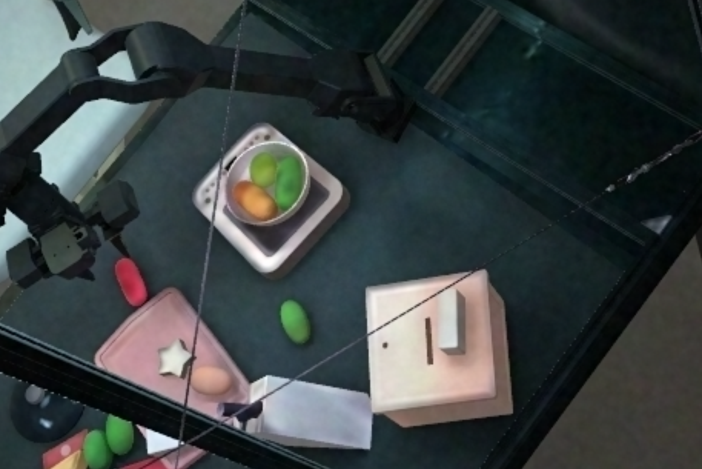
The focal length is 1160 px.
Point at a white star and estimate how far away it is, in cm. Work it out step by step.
Position in the image: (169, 362)
Edge pixels: (171, 374), (177, 338)
Size in the image = sqrt((177 - 171)**2 + (374 - 338)**2) = 36 px
True size ~ 4.9 cm
Depth = focal length * true size / size in the image = 1160 * 4.9 / 36 = 157.9 cm
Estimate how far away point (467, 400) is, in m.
1.313
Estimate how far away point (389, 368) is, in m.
1.353
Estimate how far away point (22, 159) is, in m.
1.349
